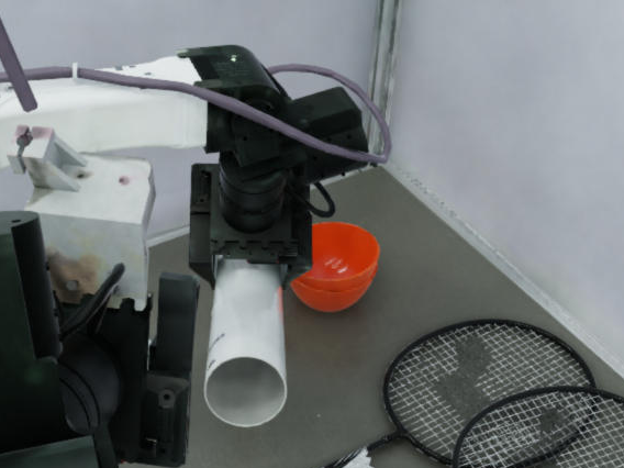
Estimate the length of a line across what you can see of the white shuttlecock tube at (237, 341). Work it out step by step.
Actual size ≈ 6.2 cm
Edge pixels: (210, 338), (284, 346)
Size in the image = √((284 − 210)² + (346 − 338)²) = 74 px
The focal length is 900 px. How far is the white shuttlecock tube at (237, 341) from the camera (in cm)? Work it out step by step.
Distance = focal length × actual size ÷ size in the image = 900 × 6.2 ÷ 74 = 75.4 cm
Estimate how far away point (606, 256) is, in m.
1.047
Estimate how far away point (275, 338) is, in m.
0.730
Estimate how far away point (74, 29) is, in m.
1.041
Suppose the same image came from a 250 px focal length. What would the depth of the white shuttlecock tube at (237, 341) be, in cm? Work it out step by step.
Distance = focal length × actual size ÷ size in the image = 250 × 6.2 ÷ 74 = 20.9 cm
